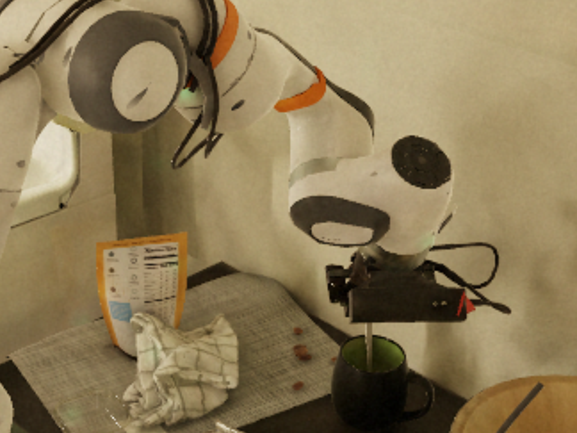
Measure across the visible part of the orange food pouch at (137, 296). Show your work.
True size ~ 12.4 cm
Endpoints: (99, 296), (184, 296)
Size in the image = 184 - 99 = 85 px
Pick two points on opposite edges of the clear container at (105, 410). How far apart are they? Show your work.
True size ~ 9.2 cm
Endpoints: (62, 428), (126, 406)
Size in the image = sqrt((126 - 62)**2 + (428 - 406)**2) = 68 px
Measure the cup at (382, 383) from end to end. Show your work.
True size ~ 12.9 cm
Endpoints: (331, 383), (430, 383)
Size in the image = 430 - 331 = 99 px
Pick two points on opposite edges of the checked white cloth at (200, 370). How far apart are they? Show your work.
True size ~ 14.1 cm
Endpoints: (137, 370), (238, 370)
Size in the image = 238 - 137 = 101 px
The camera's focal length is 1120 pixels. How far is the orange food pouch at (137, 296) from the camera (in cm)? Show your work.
Distance = focal length * true size / size in the image = 1120 * 12.4 / 85 = 163.4 cm
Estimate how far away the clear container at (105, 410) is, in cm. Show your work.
Distance = focal length * true size / size in the image = 1120 * 9.2 / 68 = 151.5 cm
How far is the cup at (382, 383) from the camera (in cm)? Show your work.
Distance = focal length * true size / size in the image = 1120 * 12.9 / 99 = 145.9 cm
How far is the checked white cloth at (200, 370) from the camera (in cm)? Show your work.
Distance = focal length * true size / size in the image = 1120 * 14.1 / 101 = 156.4 cm
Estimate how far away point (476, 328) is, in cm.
152.0
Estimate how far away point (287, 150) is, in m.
1.711
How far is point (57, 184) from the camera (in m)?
1.780
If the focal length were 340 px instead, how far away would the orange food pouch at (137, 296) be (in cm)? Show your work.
Distance = focal length * true size / size in the image = 340 * 12.4 / 85 = 49.6 cm
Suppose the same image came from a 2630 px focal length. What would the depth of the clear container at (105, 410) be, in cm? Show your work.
Distance = focal length * true size / size in the image = 2630 * 9.2 / 68 = 355.8 cm
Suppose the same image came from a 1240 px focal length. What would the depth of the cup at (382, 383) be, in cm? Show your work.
Distance = focal length * true size / size in the image = 1240 * 12.9 / 99 = 161.6 cm
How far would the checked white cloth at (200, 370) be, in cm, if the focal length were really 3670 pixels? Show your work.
Distance = focal length * true size / size in the image = 3670 * 14.1 / 101 = 512.3 cm
